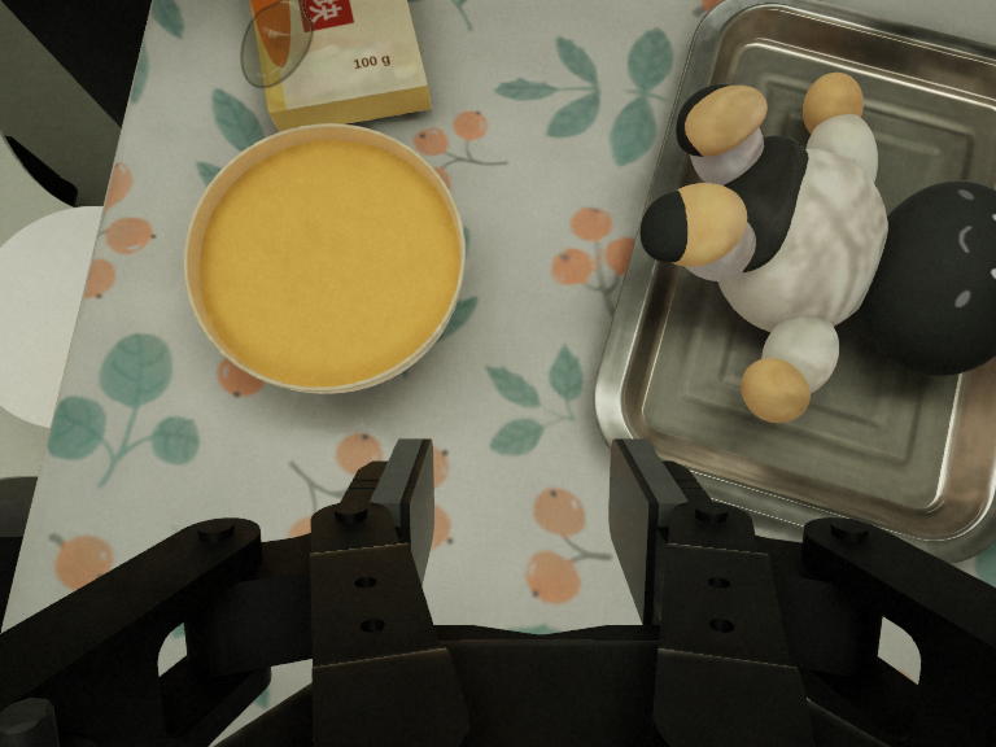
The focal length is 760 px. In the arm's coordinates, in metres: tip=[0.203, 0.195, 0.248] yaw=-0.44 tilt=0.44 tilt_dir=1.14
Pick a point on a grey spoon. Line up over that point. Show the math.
Grey spoon: pixel (263, 38)
Where the gripper would land: (510, 515)
Gap right in the picture ≈ -0.116 m
Gap up in the picture ≈ 0.220 m
Picture right, in the arm's axes = (cos(yaw), sin(yaw)) = (cos(-0.44), sin(-0.44)) = (0.905, -0.426)
Picture up, in the arm's axes = (-sin(yaw), cos(yaw)) = (0.426, 0.905)
Move = gap right · picture right + gap up · picture up = -0.116 · (0.905, -0.426) + 0.220 · (0.426, 0.905) = (-0.011, 0.249) m
Goal = tip + move = (0.203, 0.195) + (-0.011, 0.249) = (0.192, 0.444) m
Length of the move = √((-0.011)² + 0.249²) = 0.249 m
Lined up before moving (within 0.02 m)? 0.249 ≥ 0.02, so no
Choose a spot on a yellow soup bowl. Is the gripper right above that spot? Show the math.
Yellow soup bowl: pixel (337, 240)
Where the gripper would land: (510, 515)
Gap right in the picture ≈ -0.074 m
Gap up in the picture ≈ 0.114 m
Picture right, in the arm's axes = (cos(yaw), sin(yaw)) = (cos(-0.44), sin(-0.44)) = (0.905, -0.426)
Picture up, in the arm's axes = (-sin(yaw), cos(yaw)) = (0.426, 0.905)
Move = gap right · picture right + gap up · picture up = -0.074 · (0.905, -0.426) + 0.114 · (0.426, 0.905) = (-0.018, 0.135) m
Goal = tip + move = (0.203, 0.195) + (-0.018, 0.135) = (0.185, 0.330) m
Length of the move = √((-0.018)² + 0.135²) = 0.136 m
Lined up (within 0.02 m)? 0.136 ≥ 0.02, so no
